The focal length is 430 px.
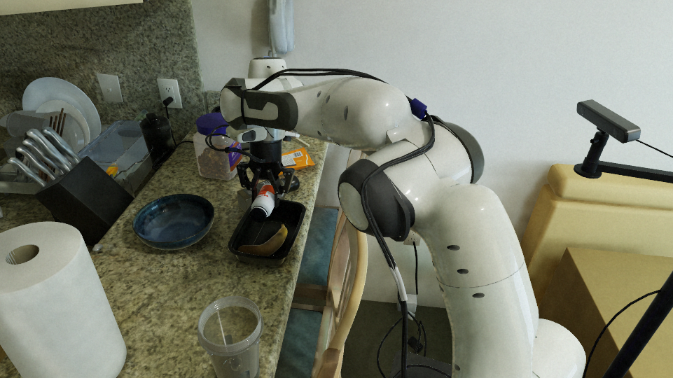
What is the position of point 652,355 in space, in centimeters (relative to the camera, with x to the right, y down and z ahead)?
(87.6, 46.1, 120.2)

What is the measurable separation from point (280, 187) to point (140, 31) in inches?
33.91

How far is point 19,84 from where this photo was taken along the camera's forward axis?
161.9cm

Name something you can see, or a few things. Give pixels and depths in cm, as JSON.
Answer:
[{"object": "white paper towel roll", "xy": [53, 292], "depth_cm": 59.5}, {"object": "telephone handset", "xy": [276, 19], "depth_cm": 133.1}]

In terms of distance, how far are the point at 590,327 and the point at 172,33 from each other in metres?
1.665

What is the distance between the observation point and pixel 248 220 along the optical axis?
108.7cm

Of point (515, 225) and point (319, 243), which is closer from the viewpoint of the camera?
point (319, 243)

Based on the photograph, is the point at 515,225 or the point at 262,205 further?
the point at 515,225

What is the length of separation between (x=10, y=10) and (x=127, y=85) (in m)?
0.606

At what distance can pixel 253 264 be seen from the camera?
100.0 cm

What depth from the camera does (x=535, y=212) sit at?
1697 millimetres

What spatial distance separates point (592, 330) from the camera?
134.7cm

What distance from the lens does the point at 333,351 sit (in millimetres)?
747

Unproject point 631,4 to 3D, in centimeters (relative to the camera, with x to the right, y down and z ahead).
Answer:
(87.8, -55.0, 129.4)

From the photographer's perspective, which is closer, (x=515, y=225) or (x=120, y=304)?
(x=120, y=304)

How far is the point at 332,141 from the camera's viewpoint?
0.667 meters

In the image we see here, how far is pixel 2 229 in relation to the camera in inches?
48.78

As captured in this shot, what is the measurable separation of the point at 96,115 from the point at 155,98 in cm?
22.5
